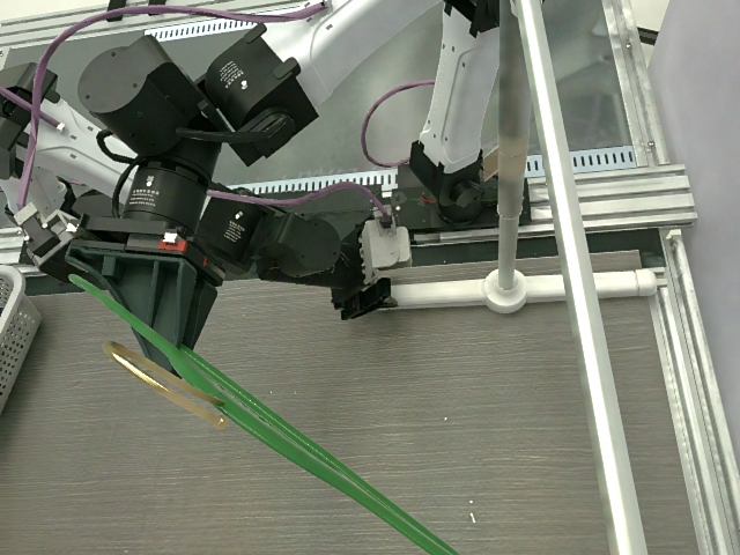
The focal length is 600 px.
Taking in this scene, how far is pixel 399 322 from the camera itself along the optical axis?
2.718 ft

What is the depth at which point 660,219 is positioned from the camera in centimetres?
82.2

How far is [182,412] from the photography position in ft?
2.729

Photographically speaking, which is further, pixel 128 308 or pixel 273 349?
pixel 273 349

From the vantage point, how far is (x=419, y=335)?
81.5 centimetres

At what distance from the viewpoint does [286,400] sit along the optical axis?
0.811 m

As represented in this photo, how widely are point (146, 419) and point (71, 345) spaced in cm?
18.4

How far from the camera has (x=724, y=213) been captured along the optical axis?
0.729 meters

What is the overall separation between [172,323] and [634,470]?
1.836 feet

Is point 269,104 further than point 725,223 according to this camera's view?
No

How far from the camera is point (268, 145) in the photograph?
48.5 centimetres

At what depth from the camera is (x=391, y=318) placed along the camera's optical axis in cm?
83.3

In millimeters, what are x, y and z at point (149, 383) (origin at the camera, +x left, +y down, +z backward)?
(72, 35, -197)

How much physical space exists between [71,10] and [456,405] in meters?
1.127

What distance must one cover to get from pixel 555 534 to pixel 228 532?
398 millimetres

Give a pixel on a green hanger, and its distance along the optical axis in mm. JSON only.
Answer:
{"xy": [193, 374], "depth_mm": 291}

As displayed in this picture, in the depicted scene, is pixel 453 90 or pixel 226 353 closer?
pixel 453 90

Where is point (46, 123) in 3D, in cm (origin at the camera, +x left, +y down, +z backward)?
(30.7, -14.7, -56.9)
